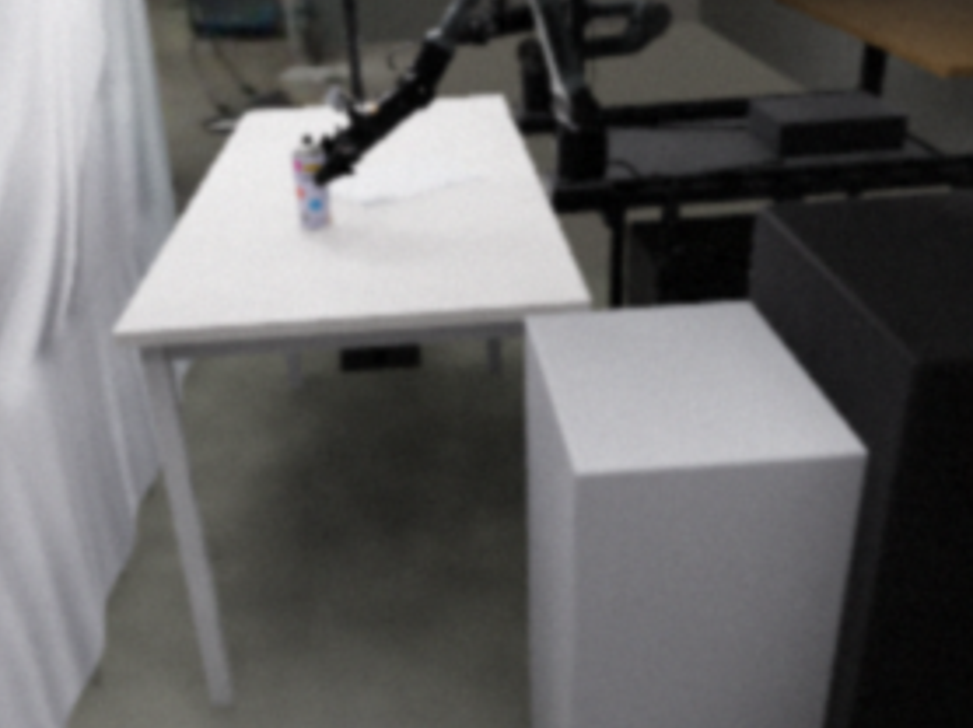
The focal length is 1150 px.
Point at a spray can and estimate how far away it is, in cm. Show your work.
Pixel: (316, 218)
Opposite edges: (305, 133), (317, 230)
Apparent span = sqrt((317 - 305)^2 + (230 - 133)^2) = 98 px
Actual span: about 16.5 cm
Depth = focal length * actual span / apparent span = 1150 * 16.5 / 98 = 193.6 cm
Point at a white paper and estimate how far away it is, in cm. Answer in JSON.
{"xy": [414, 173], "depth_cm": 233.8}
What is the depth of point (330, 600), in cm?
239.5
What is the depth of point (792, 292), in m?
1.458
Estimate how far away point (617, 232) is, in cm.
278.5
